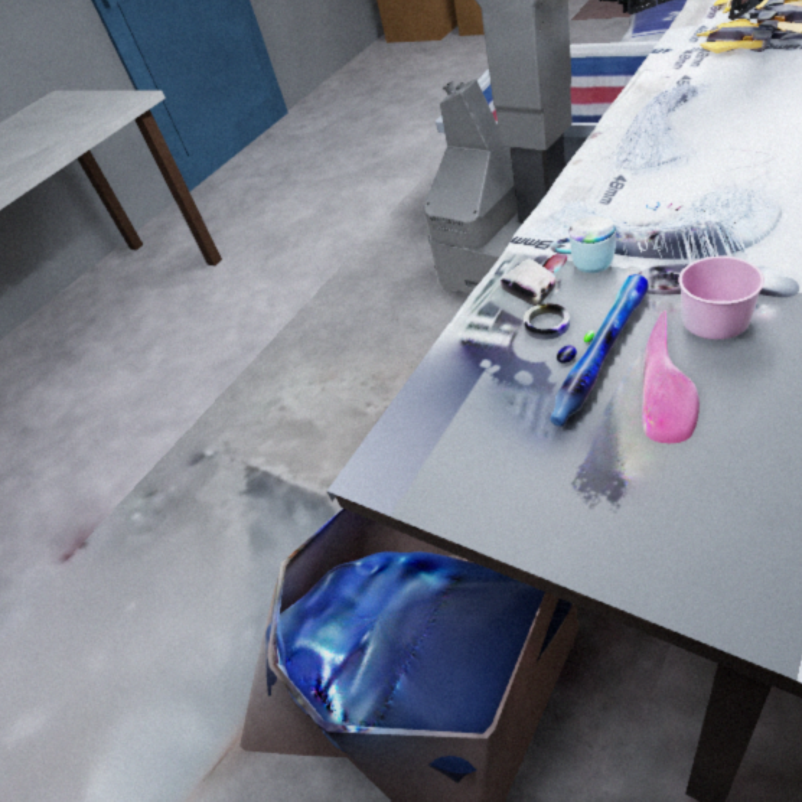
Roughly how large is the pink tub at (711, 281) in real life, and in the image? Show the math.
True span ≈ 12.4 cm
Opposite edges: (721, 256), (721, 338)
Apparent span = 338 − 256 = 82 px
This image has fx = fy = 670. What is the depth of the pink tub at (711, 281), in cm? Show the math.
Depth = focal length × true span ÷ apparent span = 670 × 12.4 ÷ 82 = 101.3 cm
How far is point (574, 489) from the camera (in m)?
0.86
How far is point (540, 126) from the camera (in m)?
1.89
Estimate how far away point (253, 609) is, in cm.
170.6
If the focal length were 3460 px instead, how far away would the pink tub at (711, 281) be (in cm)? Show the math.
Depth = focal length × true span ÷ apparent span = 3460 × 12.4 ÷ 82 = 523.2 cm
